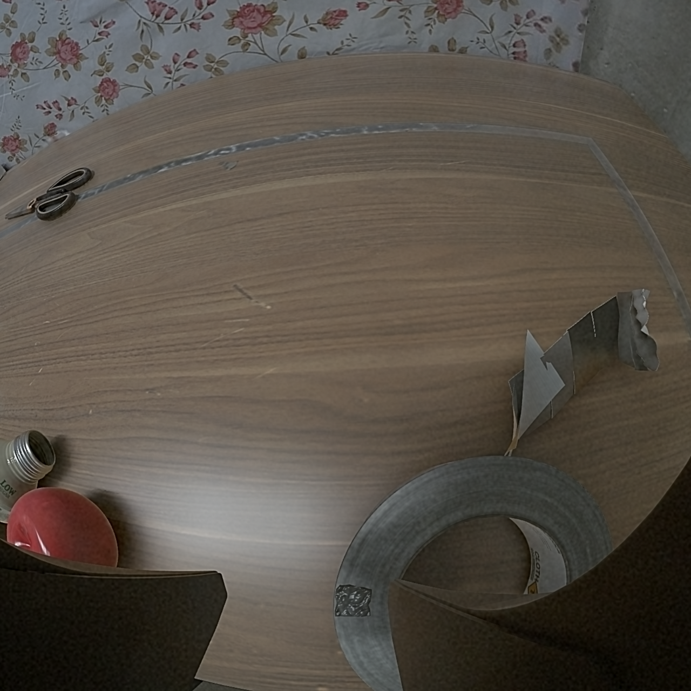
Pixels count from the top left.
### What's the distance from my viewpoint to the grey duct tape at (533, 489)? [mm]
128 mm from the camera.

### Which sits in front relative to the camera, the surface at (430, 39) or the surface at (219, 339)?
The surface at (219, 339) is closer.

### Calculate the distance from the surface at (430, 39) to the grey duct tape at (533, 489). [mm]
approx 637 mm

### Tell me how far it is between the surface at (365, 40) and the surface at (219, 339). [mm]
I'd say 538 mm.

